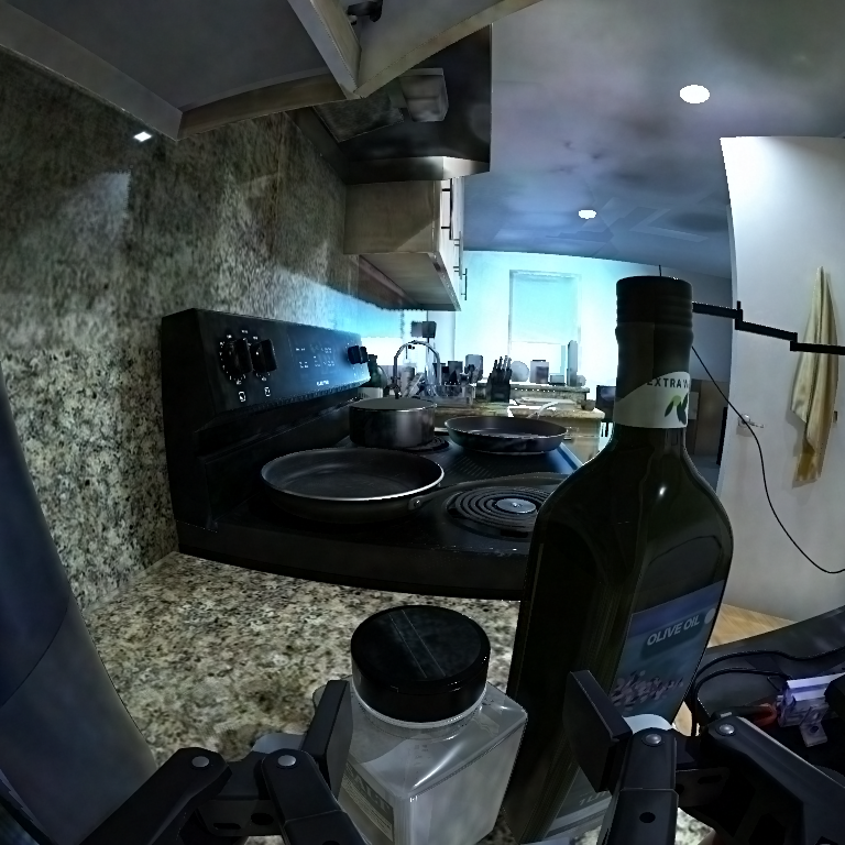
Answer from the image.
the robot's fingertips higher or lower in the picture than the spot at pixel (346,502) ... Lower
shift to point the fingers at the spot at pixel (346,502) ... 10.3 centimetres left, 1.7 centimetres up
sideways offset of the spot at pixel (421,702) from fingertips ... 1.2 centimetres left
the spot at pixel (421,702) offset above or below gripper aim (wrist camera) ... 0.7 centimetres down
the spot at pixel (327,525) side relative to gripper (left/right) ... Left
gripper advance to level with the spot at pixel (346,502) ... 37.0 centimetres
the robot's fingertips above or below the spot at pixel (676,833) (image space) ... Above
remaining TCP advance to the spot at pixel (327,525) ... 41.8 centimetres
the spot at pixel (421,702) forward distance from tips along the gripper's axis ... 0.5 centimetres
